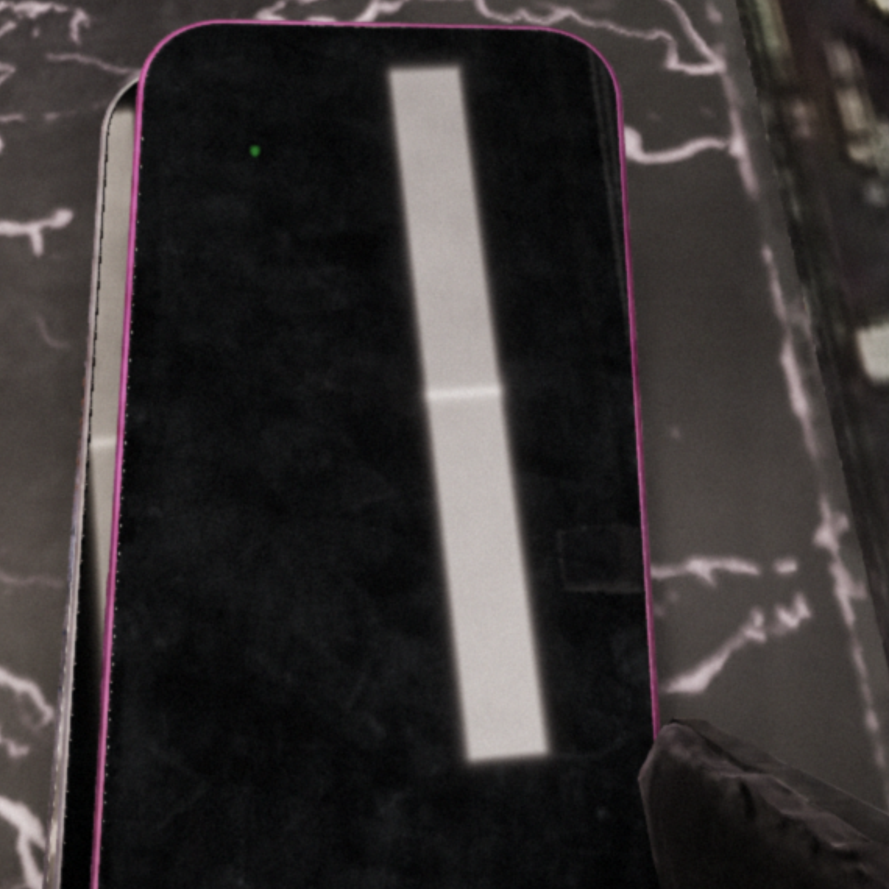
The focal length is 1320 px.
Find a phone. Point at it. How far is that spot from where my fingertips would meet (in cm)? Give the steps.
Where the fingertips would meet: pixel (235, 701), depth ≈ 14.0 cm
Phone: pixel (356, 802), depth ≈ 16.4 cm
Ahead = object depth − fingertip depth = 16.4 − 14.0 = 2.4 cm
Right of the fingertips ≈ 1.3 cm
Down from the fingertips ≈ 1.7 cm
Total distance = √(ahead² + right² + down²) = √(2.4² + 1.3² + 1.7²) = 3.2 cm
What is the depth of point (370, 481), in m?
0.17
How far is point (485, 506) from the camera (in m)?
0.17
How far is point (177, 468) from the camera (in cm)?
17.5
